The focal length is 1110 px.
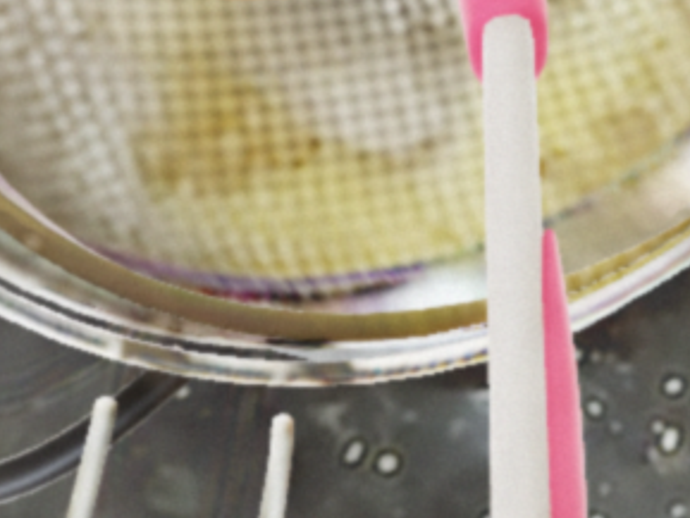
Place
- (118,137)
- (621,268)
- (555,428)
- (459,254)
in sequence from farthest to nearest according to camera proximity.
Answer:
(118,137)
(459,254)
(621,268)
(555,428)

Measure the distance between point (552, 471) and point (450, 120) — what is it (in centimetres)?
18.2

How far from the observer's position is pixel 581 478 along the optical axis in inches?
4.03

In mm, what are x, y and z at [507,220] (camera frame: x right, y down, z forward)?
(16, -4, 108)

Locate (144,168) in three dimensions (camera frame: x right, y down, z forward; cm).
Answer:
(-4.5, -2.1, 26.5)

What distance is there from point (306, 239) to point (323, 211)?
0.40 inches

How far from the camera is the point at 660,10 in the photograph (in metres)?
0.26

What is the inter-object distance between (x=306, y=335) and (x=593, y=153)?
8.5 centimetres

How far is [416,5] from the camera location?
0.29 m

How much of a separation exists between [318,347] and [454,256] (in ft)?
0.15

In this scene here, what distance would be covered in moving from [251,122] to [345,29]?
36 millimetres

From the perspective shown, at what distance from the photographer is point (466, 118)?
27.3 centimetres

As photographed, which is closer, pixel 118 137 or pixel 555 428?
pixel 555 428

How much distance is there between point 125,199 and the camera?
258 millimetres

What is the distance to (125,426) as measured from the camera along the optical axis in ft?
0.75

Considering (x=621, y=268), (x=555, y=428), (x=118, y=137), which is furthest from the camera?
(x=118, y=137)

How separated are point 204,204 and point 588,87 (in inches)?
3.73

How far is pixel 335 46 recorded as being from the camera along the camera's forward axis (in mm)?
288

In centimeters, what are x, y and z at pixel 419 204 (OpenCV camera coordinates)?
(1.7, -1.3, 26.1)

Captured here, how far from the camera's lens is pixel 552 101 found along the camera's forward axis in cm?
26.7

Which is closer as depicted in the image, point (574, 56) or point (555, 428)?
point (555, 428)

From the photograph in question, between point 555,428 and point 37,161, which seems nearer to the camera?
point 555,428

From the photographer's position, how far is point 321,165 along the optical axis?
27.1 centimetres
